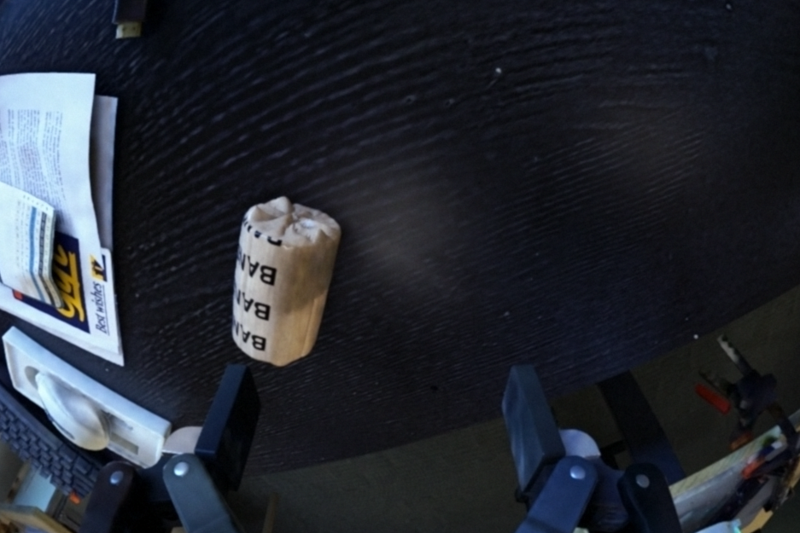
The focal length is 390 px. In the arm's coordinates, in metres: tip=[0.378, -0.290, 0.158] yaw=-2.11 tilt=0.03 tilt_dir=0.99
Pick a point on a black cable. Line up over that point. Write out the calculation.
Black cable: at (129, 2)
Going straight down, the gripper lands at: (388, 249)
Gap right in the picture ≈ -0.132 m
Gap up in the picture ≈ 0.154 m
Picture right, in the arm's axes = (cos(yaw), sin(yaw)) = (cos(-2.11), sin(-2.11)) = (-0.513, -0.858)
Picture up, in the arm's axes = (-sin(yaw), cos(yaw)) = (0.858, -0.513)
Move = gap right × picture right + gap up × picture up = -0.132 × (-0.513, -0.858) + 0.154 × (0.858, -0.513) = (0.200, 0.034) m
Goal = tip + move = (0.378, -0.290) + (0.200, 0.034) = (0.578, -0.256) m
Distance to move = √(0.200² + 0.034²) = 0.203 m
Already lined up (within 0.02 m)? 0.203 ≥ 0.02, so no
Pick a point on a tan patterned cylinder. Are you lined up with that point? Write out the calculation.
Tan patterned cylinder: at (263, 319)
Going straight down, the gripper lands at: (388, 249)
Gap right in the picture ≈ -0.061 m
Gap up in the picture ≈ -0.015 m
Picture right, in the arm's axes = (cos(yaw), sin(yaw)) = (cos(-2.11), sin(-2.11)) = (-0.513, -0.858)
Picture up, in the arm's axes = (-sin(yaw), cos(yaw)) = (0.858, -0.513)
Move = gap right × picture right + gap up × picture up = -0.061 × (-0.513, -0.858) + (-0.015) × (0.858, -0.513) = (0.018, 0.060) m
Goal = tip + move = (0.378, -0.290) + (0.018, 0.060) = (0.396, -0.230) m
Distance to move = √(0.018² + 0.060²) = 0.063 m
Lined up (within 0.02 m)? 0.063 ≥ 0.02, so no
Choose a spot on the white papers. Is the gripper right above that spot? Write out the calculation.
White papers: at (9, 131)
Going straight down, the gripper lands at: (388, 249)
Gap right in the picture ≈ -0.265 m
Gap up in the picture ≈ 0.107 m
Picture right, in the arm's axes = (cos(yaw), sin(yaw)) = (cos(-2.11), sin(-2.11)) = (-0.513, -0.858)
Picture up, in the arm's axes = (-sin(yaw), cos(yaw)) = (0.858, -0.513)
Move = gap right × picture right + gap up × picture up = -0.265 × (-0.513, -0.858) + 0.107 × (0.858, -0.513) = (0.228, 0.172) m
Goal = tip + move = (0.378, -0.290) + (0.228, 0.172) = (0.606, -0.118) m
Distance to move = √(0.228² + 0.172²) = 0.286 m
Lined up (within 0.02 m)? 0.286 ≥ 0.02, so no
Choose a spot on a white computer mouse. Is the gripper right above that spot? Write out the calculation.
White computer mouse: at (78, 413)
Going straight down, the gripper lands at: (388, 249)
Gap right in the picture ≈ -0.286 m
Gap up in the picture ≈ -0.141 m
Picture right, in the arm's axes = (cos(yaw), sin(yaw)) = (cos(-2.11), sin(-2.11)) = (-0.513, -0.858)
Picture up, in the arm's axes = (-sin(yaw), cos(yaw)) = (0.858, -0.513)
Move = gap right × picture right + gap up × picture up = -0.286 × (-0.513, -0.858) + (-0.141) × (0.858, -0.513) = (0.026, 0.318) m
Goal = tip + move = (0.378, -0.290) + (0.026, 0.318) = (0.404, 0.028) m
Distance to move = √(0.026² + 0.318²) = 0.319 m
Lined up (within 0.02 m)? 0.319 ≥ 0.02, so no
